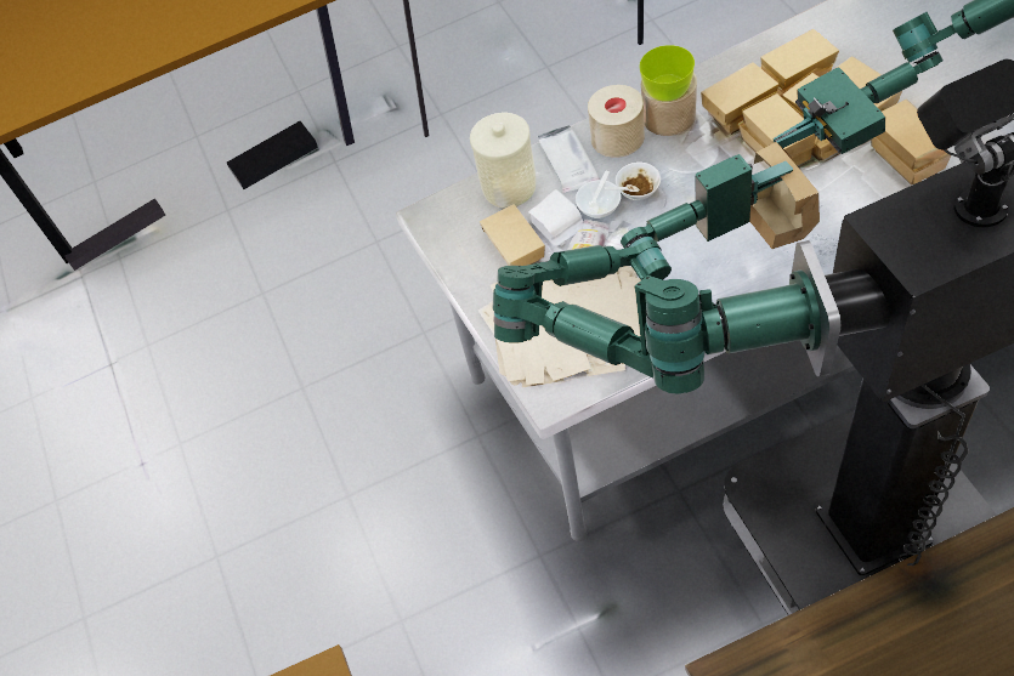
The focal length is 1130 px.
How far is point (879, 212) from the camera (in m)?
1.586
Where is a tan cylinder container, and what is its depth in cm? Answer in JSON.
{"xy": [616, 147], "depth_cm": 263.6}
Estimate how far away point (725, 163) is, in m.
1.995
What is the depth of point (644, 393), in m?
2.936
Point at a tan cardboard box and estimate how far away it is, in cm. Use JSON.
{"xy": [783, 215], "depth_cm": 216.0}
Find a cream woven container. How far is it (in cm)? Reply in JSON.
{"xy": [510, 180], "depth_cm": 256.0}
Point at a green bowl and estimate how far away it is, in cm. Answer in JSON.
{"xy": [667, 81], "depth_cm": 260.6}
